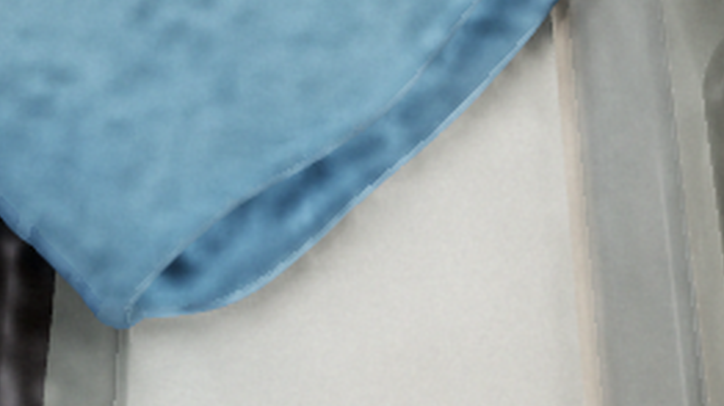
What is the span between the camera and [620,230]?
0.655ft

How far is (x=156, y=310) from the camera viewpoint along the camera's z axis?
193 mm

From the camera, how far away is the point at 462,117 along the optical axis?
211 mm

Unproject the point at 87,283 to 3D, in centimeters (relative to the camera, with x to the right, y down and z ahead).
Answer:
(-2.8, 0.8, 18.9)

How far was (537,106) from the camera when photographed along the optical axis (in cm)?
21.2

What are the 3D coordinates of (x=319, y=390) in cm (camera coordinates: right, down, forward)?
(-0.5, 2.0, 19.7)

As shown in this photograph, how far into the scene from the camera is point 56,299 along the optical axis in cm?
19.6

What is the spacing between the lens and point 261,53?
0.20m

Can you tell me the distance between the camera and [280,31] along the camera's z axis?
0.20 meters

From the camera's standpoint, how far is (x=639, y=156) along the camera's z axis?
0.20m

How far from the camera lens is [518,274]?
0.666 feet
